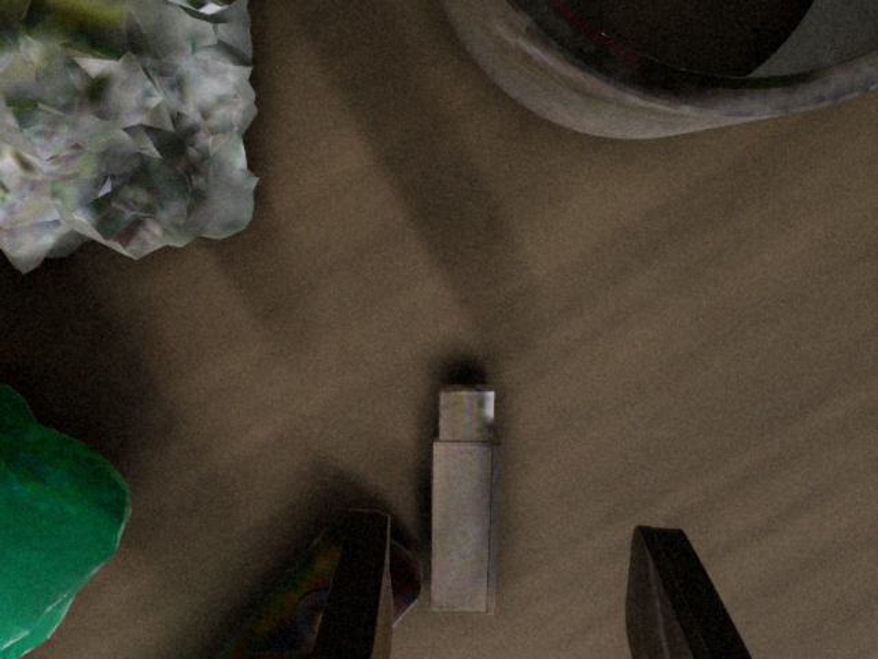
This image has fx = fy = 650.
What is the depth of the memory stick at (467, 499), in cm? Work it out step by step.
Real size ≈ 1.5 cm
Opposite edges: (431, 498), (499, 500)
Size in the image = sqrt((499 - 431)^2 + (500 - 498)^2) = 68 px
Distance from the camera = focal length * real size / size in the image = 650 * 1.5 / 68 = 14.3 cm
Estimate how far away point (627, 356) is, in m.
0.14
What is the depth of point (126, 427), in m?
0.15
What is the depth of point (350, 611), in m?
0.08
